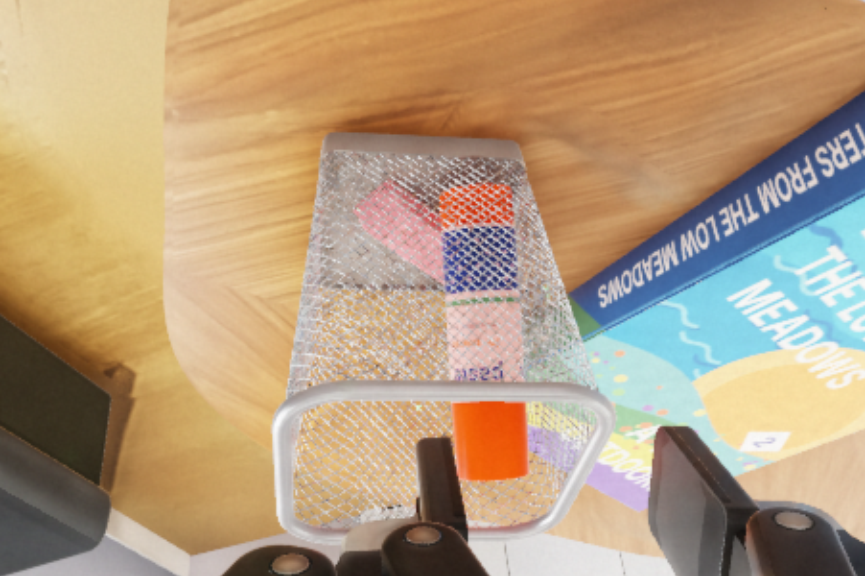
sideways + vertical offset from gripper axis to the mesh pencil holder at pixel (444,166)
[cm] Left: 1.5 centimeters, up: 4.6 centimeters
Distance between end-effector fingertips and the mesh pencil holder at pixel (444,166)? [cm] 17.3 centimeters
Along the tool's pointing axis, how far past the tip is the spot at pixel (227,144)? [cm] 17.8 centimeters
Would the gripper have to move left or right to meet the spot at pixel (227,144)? Left
